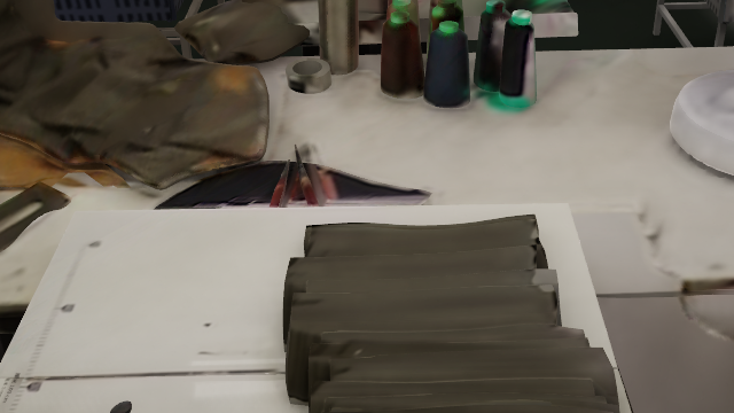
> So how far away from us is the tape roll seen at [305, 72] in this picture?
138 cm from the camera.
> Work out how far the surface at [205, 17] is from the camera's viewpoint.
Around 149 cm.
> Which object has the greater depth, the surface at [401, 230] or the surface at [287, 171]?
That's the surface at [287, 171].
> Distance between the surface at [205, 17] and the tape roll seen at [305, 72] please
It's about 23 cm.
